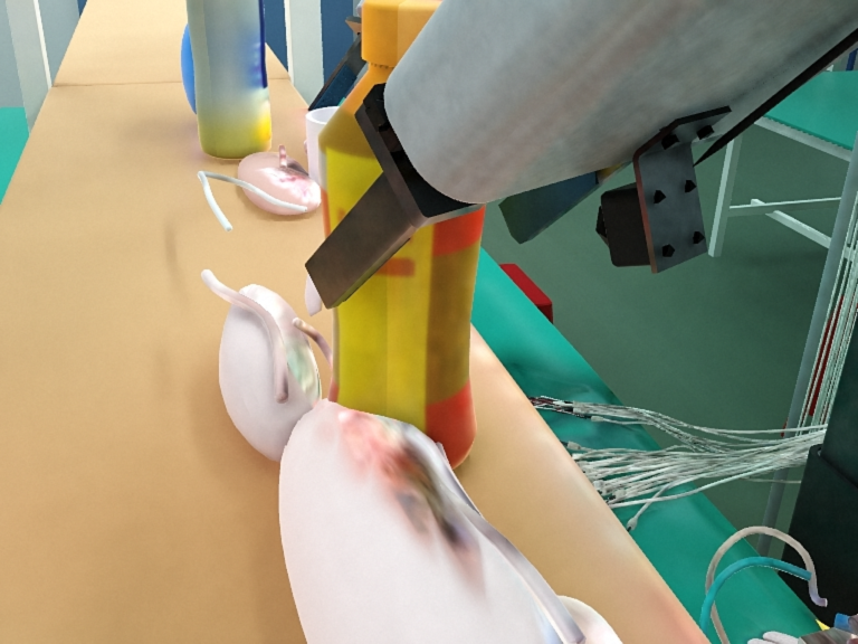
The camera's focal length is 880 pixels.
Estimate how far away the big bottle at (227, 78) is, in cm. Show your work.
True size ~ 6.6 cm
Edge pixels: (194, 81), (266, 76)
Size in the image = sqrt((266 - 194)**2 + (81 - 76)**2) = 72 px
Distance from the camera = focal length * true size / size in the image = 880 * 6.6 / 72 = 80.7 cm
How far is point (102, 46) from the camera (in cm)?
137.3
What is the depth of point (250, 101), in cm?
81.5
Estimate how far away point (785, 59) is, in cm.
24.3
